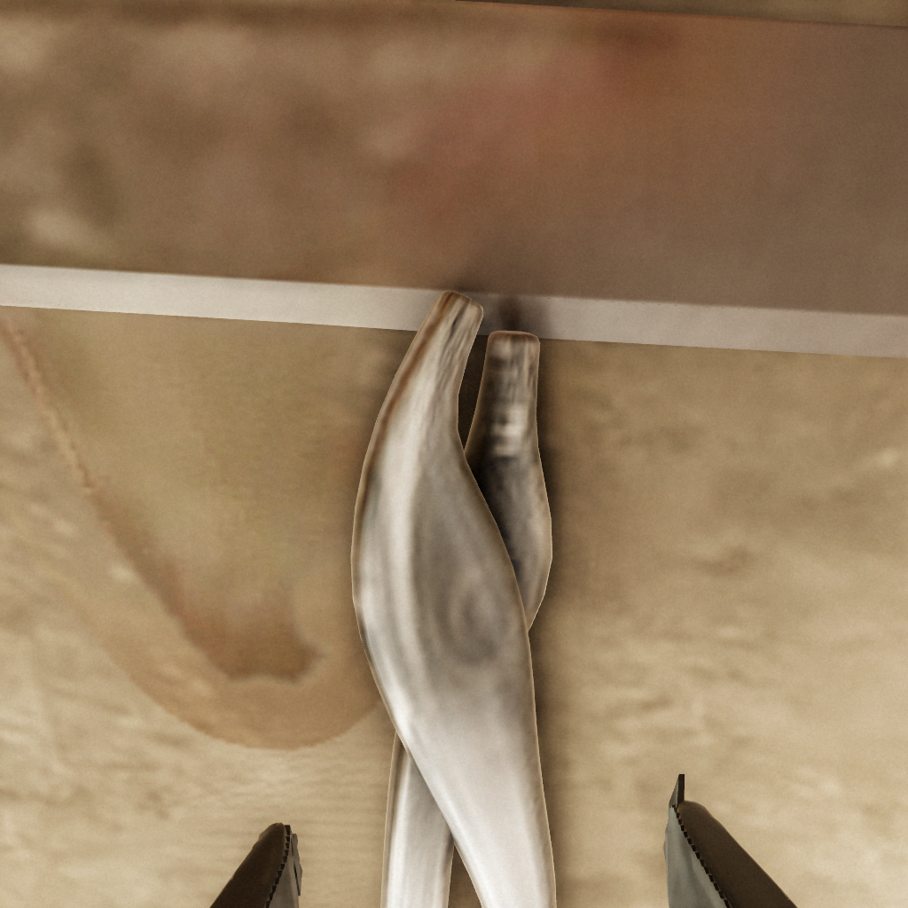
To be level with the point at (577, 88), the gripper must still advance 3 centimetres.
Centering the claw on the silver pliers means moving it 1 centimetre to the left and 4 centimetres up.
The TCP must translate sideways to align with the point at (577, 88), by 1 centimetre to the right.
Distance from the fingertips to the point at (752, 808): 5 centimetres.
To line the gripper up with the point at (711, 550), it should move 4 centimetres to the right and 3 centimetres up.
